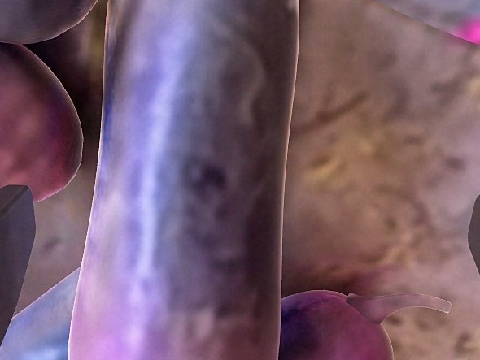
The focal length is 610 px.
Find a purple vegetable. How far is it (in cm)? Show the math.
Position in the image: (183, 318)
Edges: (96, 165), (285, 178)
Apparent size = √((285 − 96)² + (178 − 165)²) = 189 px
Physical size ≈ 5.8 cm
Depth = focal length × physical size ÷ apparent size = 610 × 5.8 ÷ 189 = 18.7 cm
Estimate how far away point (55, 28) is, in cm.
18.7
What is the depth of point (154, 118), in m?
0.175
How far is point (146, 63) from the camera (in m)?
0.175
